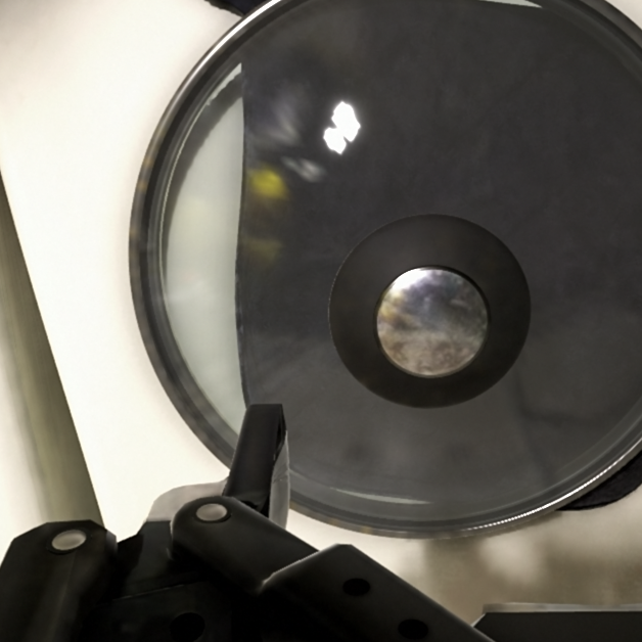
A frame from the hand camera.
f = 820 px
Is the point at (261, 407) or is the glass pot lid located at (418, 350) the farther one from the camera?

the glass pot lid located at (418, 350)

Checking: how far is the glass pot lid located at (418, 350) from the point at (147, 104)?

12.2 centimeters

Assess if the point at (147, 104) is at a larger distance from the camera than the point at (140, 575). Yes or no?

yes

